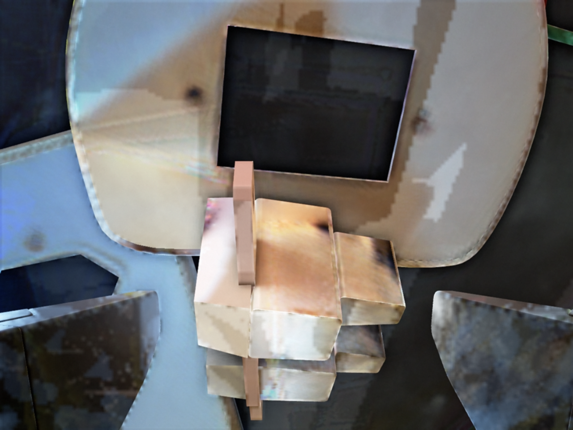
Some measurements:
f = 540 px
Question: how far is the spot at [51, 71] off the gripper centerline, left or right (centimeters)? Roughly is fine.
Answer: Left 7 cm

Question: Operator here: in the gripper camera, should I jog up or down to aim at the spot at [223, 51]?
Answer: Up

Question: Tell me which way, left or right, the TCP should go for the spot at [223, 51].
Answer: Left

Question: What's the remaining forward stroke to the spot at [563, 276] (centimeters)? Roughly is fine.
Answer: 4 cm

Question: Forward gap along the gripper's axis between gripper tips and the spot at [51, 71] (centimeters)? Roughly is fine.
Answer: 4 cm

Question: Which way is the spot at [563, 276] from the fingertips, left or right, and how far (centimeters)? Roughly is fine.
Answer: Right 9 cm

